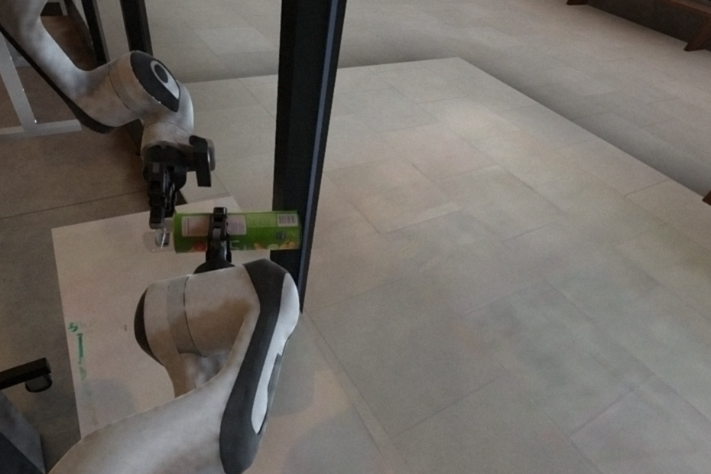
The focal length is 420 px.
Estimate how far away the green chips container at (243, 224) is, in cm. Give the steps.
Actual size ≈ 6.6 cm
Edges: (263, 211), (265, 249)
Apparent size = √((265 - 263)² + (249 - 211)²) = 38 px
Depth = focal length × actual size / apparent size = 420 × 6.6 / 38 = 72.9 cm
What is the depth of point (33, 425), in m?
1.330
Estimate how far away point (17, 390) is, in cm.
140.0
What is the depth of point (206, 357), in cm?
48.3
